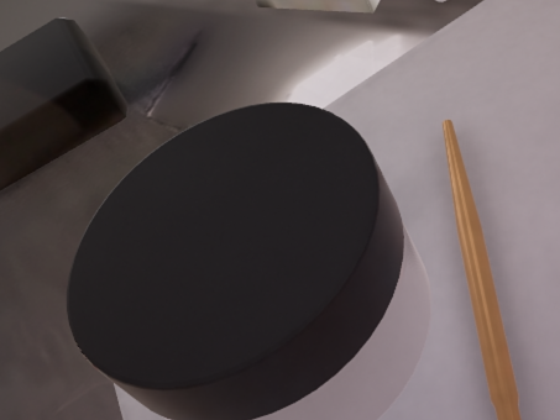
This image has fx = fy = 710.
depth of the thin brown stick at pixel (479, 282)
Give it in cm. 18 cm
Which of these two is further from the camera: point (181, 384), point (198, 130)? point (198, 130)
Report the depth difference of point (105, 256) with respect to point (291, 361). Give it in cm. 4 cm
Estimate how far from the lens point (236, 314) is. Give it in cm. 15 cm
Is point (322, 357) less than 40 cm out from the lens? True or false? true
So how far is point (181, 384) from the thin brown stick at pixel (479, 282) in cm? 8 cm
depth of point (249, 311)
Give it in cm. 15 cm
